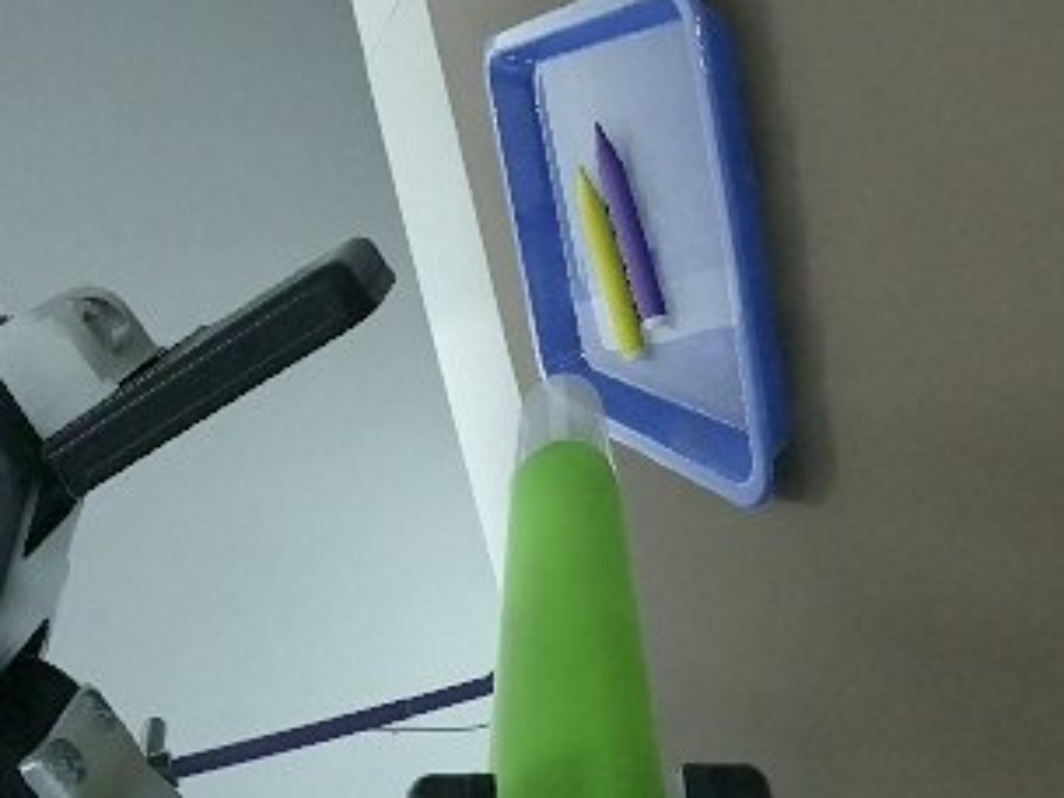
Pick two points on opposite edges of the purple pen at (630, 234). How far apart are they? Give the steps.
Physical size ≈ 12.6 cm
Endpoints: (597, 123), (658, 328)
Size in pixels = √((658 − 597)² + (328 − 123)²) = 214 px
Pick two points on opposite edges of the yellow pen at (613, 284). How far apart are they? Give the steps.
Physical size ≈ 12.7 cm
Endpoints: (579, 165), (636, 360)
Size in pixels = √((636 − 579)² + (360 − 165)²) = 203 px
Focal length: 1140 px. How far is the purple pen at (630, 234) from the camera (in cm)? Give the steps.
Distance from the camera = focal length × physical size / size in pixels = 1140 × 12.6 / 214 = 67.1 cm
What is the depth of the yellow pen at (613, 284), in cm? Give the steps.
Distance from the camera = focal length × physical size / size in pixels = 1140 × 12.7 / 203 = 71.3 cm
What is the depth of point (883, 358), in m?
0.459
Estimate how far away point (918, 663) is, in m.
0.485
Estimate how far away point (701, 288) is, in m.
0.602
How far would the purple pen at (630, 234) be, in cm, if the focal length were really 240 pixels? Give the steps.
Distance from the camera = focal length × physical size / size in pixels = 240 × 12.6 / 214 = 14.1 cm
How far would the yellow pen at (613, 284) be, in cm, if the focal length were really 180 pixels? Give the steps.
Distance from the camera = focal length × physical size / size in pixels = 180 × 12.7 / 203 = 11.3 cm
